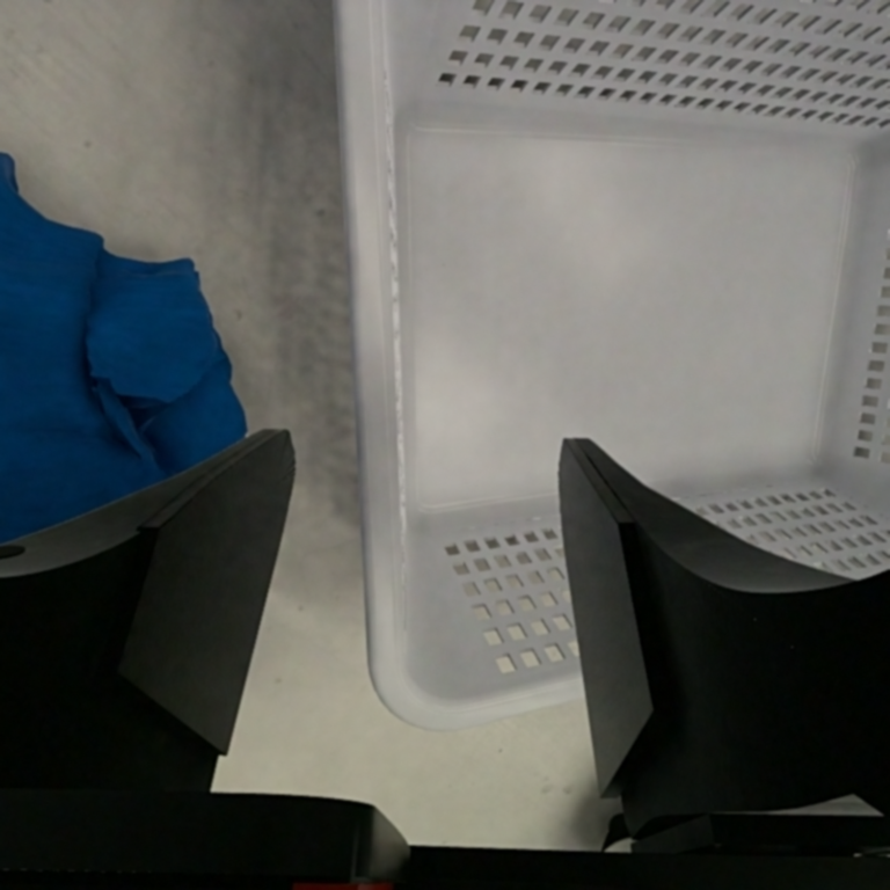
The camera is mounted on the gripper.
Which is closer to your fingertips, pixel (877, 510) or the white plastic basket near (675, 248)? The white plastic basket near (675, 248).
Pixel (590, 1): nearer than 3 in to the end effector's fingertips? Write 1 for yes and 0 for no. 0
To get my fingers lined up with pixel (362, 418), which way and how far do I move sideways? Left 0.8 in.
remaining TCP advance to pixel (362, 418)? 1.3 in.
